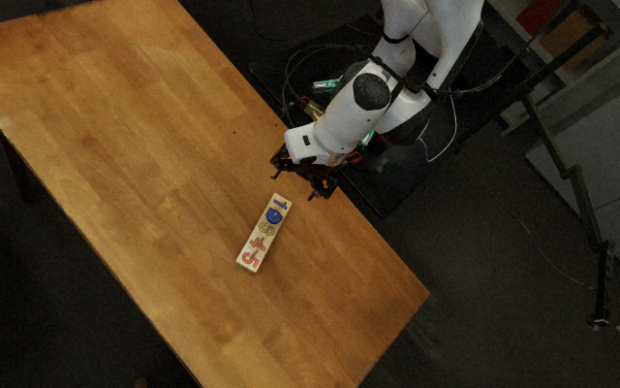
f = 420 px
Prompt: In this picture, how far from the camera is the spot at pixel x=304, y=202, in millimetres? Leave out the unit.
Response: 1116

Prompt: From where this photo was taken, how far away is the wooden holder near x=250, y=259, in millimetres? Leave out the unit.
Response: 970

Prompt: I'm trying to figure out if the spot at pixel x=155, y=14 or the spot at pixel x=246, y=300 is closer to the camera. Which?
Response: spot at pixel x=246, y=300

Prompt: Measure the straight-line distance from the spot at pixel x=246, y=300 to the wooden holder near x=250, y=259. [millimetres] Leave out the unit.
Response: 92

